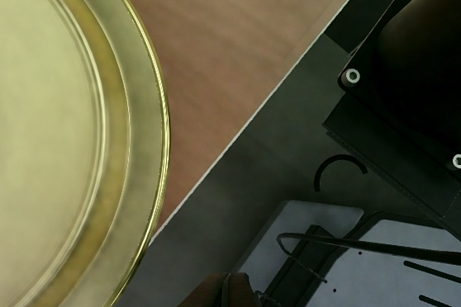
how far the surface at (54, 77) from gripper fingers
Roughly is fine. 3 in.
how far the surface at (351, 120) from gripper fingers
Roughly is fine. 5 in.
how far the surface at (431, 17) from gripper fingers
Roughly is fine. 5 in.
